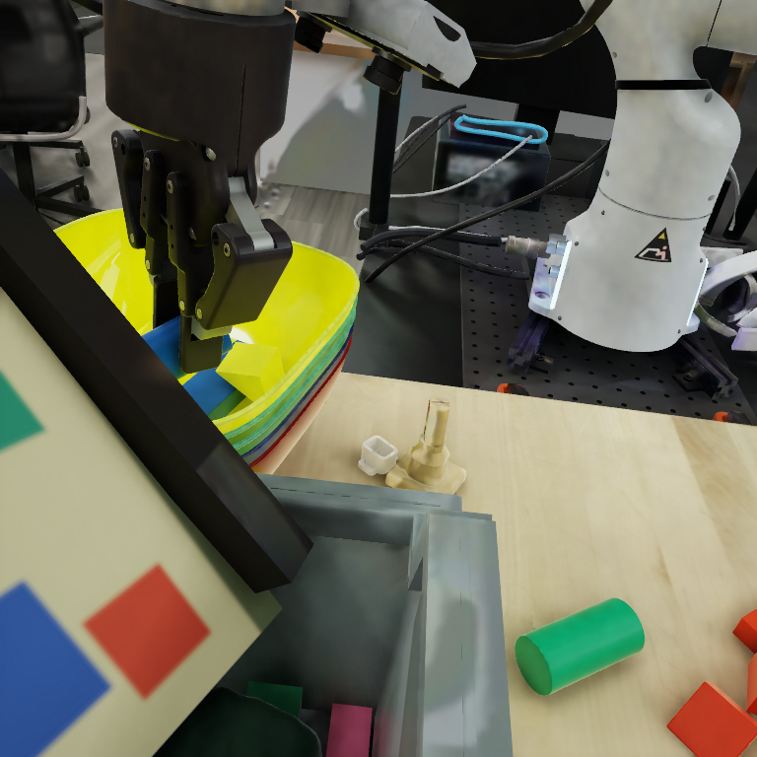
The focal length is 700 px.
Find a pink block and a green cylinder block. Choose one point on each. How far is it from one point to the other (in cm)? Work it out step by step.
Pink block: pixel (346, 719), depth ≈ 31.1 cm
Green cylinder block: pixel (555, 643), depth ≈ 34.0 cm
Gap in the image plane ≈ 10.3 cm
Depth gap = 34.0 − 31.1 = 2.9 cm
Straight-line distance = √(gap in the image plane² + depth gap²) = √(10.3² + 2.9²) = 10.7 cm
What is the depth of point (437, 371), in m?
0.74
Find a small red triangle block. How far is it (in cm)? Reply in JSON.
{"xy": [709, 727], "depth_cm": 33.2}
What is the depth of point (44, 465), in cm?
20.5
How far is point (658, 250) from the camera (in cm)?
67.0
